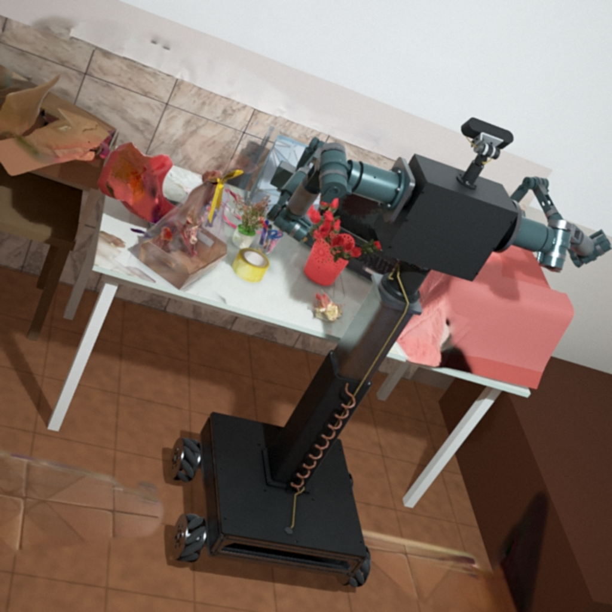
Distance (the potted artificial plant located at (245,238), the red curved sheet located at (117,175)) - 0.55 m
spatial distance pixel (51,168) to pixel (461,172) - 1.49 m
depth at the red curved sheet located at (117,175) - 3.03 m
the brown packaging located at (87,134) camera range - 3.40 m
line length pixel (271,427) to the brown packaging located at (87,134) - 1.29 m
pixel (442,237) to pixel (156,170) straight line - 1.05 m
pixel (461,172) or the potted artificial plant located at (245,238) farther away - The potted artificial plant located at (245,238)
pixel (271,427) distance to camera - 3.55 m
